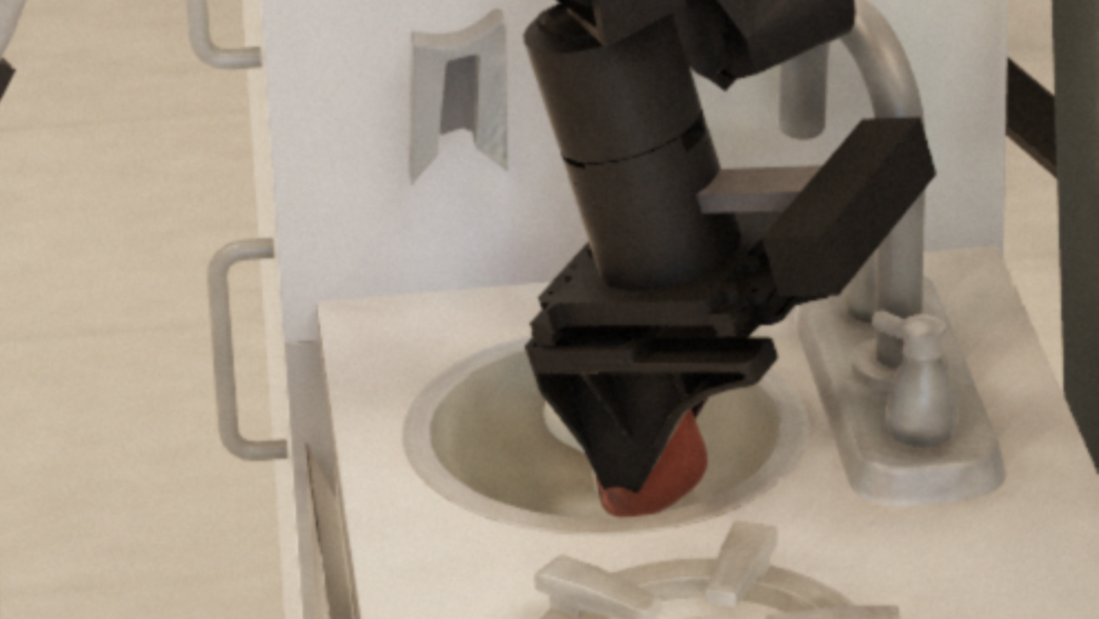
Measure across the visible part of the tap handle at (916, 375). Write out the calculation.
Actual size ≈ 5.2 cm
Edge pixels: (908, 316), (926, 447)
Size in the image = √((926 - 908)² + (447 - 316)²) = 132 px
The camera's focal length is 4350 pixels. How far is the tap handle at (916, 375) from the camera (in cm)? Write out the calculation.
Depth = focal length · actual size / size in the image = 4350 · 5.2 / 132 = 171.4 cm
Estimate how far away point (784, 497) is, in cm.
169.7
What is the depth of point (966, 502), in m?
1.69
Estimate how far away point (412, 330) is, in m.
1.82
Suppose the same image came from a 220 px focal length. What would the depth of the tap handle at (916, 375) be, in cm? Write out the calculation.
Depth = focal length · actual size / size in the image = 220 · 5.2 / 132 = 8.7 cm
